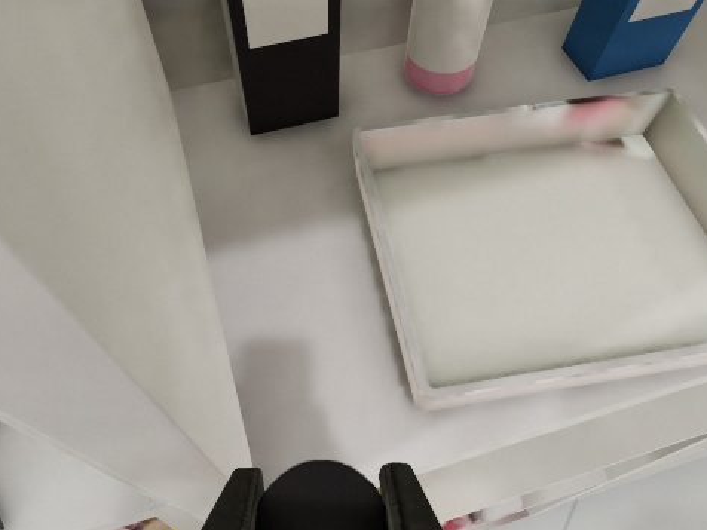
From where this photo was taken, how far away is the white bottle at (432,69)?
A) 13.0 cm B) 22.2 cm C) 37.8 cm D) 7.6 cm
C) 37.8 cm
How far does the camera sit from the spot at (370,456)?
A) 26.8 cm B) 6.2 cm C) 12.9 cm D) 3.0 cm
A) 26.8 cm
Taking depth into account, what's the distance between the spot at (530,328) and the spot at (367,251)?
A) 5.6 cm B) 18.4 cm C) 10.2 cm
C) 10.2 cm
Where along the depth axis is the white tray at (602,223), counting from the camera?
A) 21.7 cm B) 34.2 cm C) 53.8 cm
B) 34.2 cm
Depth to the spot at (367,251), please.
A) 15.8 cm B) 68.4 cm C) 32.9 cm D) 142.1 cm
C) 32.9 cm
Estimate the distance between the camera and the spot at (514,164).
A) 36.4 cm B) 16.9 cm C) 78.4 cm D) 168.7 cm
A) 36.4 cm
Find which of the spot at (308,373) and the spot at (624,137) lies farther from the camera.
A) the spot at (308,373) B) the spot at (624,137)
B) the spot at (624,137)
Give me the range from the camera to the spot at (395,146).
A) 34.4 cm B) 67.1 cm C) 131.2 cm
A) 34.4 cm
